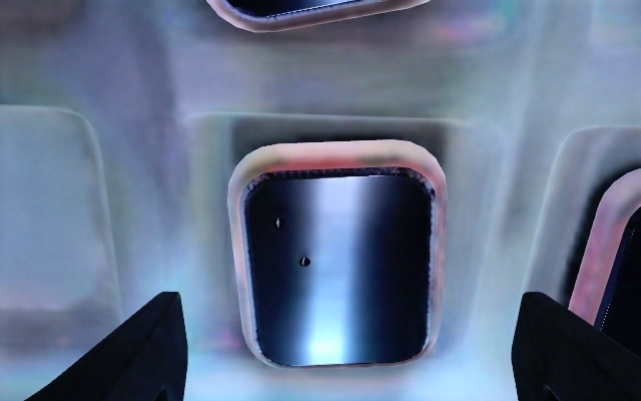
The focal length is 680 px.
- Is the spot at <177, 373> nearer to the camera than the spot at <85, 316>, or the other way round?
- I'd say the spot at <177, 373>.
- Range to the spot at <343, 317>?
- Somewhere near 0.119 meters.
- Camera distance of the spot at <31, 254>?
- That's 0.128 meters.
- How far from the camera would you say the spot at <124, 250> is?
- 0.120 meters, roughly.
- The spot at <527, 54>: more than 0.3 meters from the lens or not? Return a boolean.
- False
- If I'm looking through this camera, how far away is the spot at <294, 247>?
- 0.113 meters.
